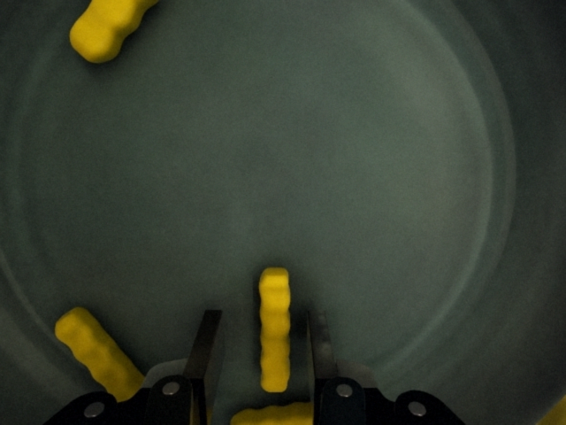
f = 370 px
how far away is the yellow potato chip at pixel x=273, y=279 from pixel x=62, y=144 90 mm
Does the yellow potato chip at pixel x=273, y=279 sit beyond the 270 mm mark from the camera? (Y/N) N
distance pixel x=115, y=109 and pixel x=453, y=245 135 mm
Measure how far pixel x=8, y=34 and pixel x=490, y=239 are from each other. 183 mm
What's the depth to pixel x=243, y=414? 158 mm
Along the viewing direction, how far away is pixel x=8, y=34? 118 mm
